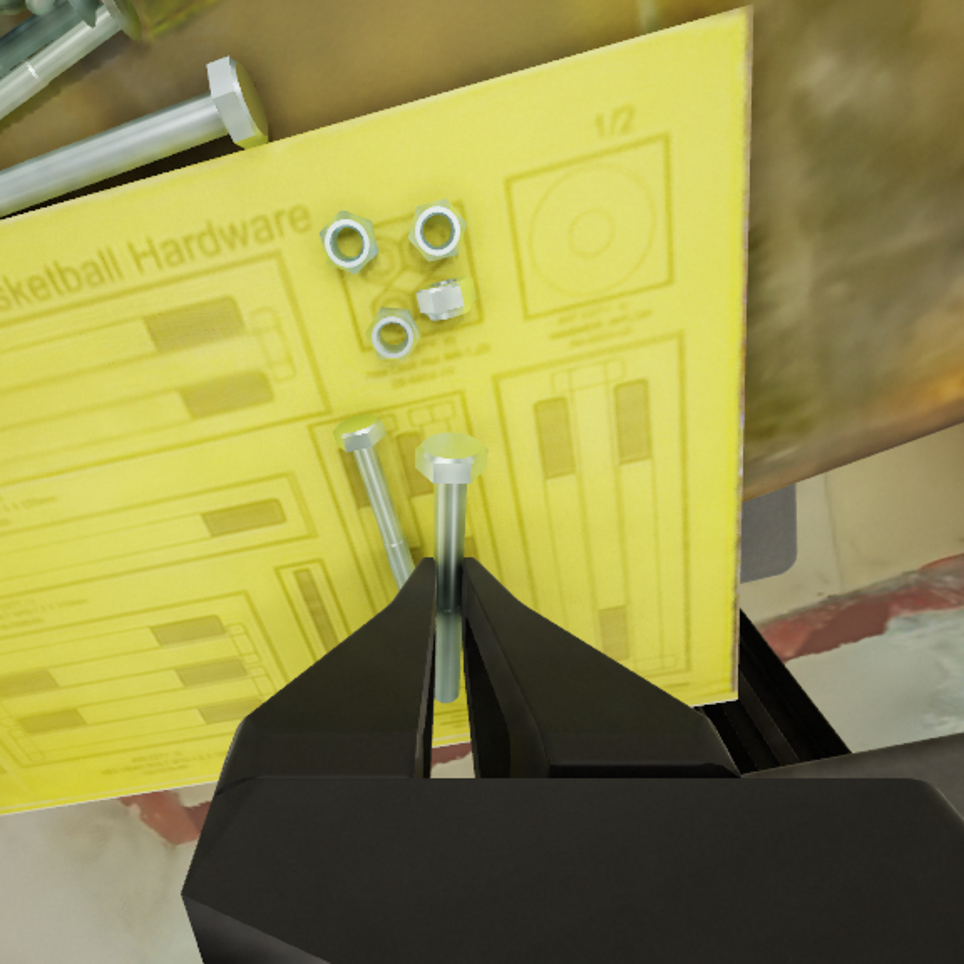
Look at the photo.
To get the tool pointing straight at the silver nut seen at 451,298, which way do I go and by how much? right by 0.1 centimetres, up by 5.9 centimetres
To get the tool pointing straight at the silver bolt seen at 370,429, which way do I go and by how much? left by 2.1 centimetres, up by 2.4 centimetres
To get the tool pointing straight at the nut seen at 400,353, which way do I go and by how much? left by 1.2 centimetres, up by 4.4 centimetres
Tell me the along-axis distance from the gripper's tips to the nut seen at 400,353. 4.0 centimetres
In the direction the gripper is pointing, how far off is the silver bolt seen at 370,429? 3.7 centimetres
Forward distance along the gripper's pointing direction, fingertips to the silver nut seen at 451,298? 3.6 centimetres
